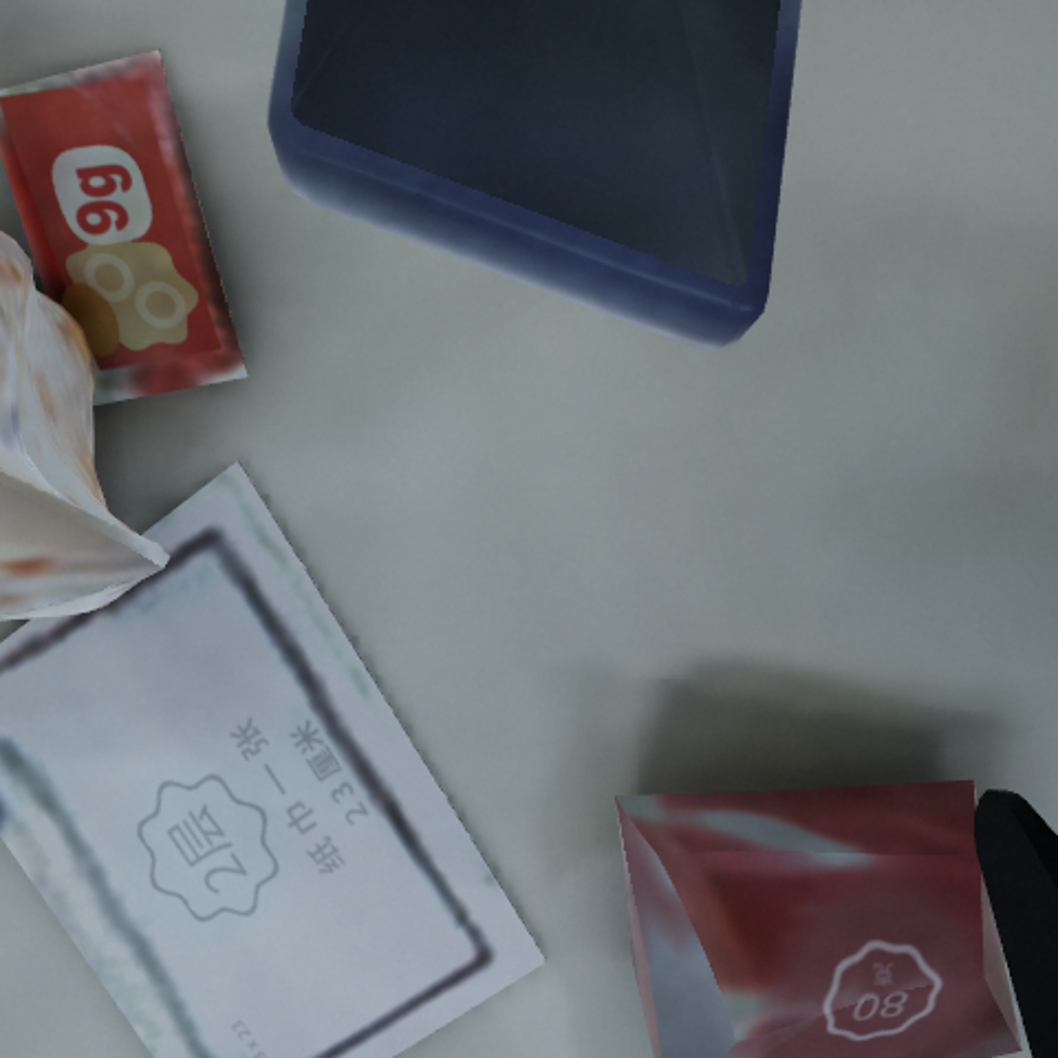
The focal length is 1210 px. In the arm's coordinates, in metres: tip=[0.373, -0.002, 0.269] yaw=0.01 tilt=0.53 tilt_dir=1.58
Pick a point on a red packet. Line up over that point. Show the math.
Red packet: pixel (69, 190)
Going straight down, the gripper lands at: (439, 404)
Error right in the image ≈ -0.095 m
Error up in the image ≈ 0.057 m
Image right, in the arm's axes = (cos(yaw), sin(yaw)) = (cos(0.01), sin(0.01)) = (1.000, 0.010)
Image up, in the arm's axes = (-sin(yaw), cos(yaw)) = (-0.010, 1.000)
Move = error right × image right + error up × image up = -0.095 × (1.000, 0.010) + 0.057 × (-0.010, 1.000) = (-0.096, 0.056) m
New position = tip + move = (0.373, -0.002) + (-0.096, 0.056) = (0.277, 0.054) m
Distance to move = √((-0.096)² + 0.056²) = 0.111 m
Already lined up (within 0.02 m)? 0.111 ≥ 0.02, so no
